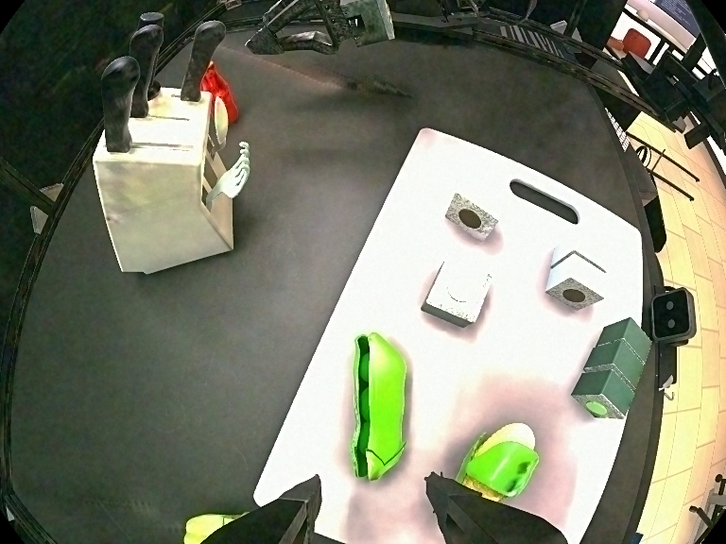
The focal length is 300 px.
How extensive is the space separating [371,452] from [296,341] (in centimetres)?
9.4

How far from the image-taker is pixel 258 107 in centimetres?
29.2

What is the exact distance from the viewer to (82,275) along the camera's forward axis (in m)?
0.223

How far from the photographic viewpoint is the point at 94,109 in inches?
10.62

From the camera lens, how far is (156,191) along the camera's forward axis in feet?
0.455

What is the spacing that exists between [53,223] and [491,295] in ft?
1.704

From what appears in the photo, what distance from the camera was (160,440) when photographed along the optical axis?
0.174m

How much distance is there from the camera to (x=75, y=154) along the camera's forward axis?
0.876 ft

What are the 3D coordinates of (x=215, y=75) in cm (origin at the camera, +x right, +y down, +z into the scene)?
(-14.6, -19.5, 22.6)

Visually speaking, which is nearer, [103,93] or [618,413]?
[103,93]

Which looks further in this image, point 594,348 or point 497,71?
point 497,71

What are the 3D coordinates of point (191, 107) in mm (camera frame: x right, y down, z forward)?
(-105, -101, 143)

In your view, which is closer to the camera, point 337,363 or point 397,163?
point 337,363

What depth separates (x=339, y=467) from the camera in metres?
0.167

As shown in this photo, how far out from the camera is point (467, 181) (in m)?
0.199

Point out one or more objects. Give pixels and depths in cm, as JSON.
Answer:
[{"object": "white knife block", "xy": [170, 224], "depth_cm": 16.9}, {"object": "green block", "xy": [634, 341], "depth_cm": 15.4}]

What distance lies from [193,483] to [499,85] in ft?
1.746

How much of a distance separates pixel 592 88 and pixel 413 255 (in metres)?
0.484
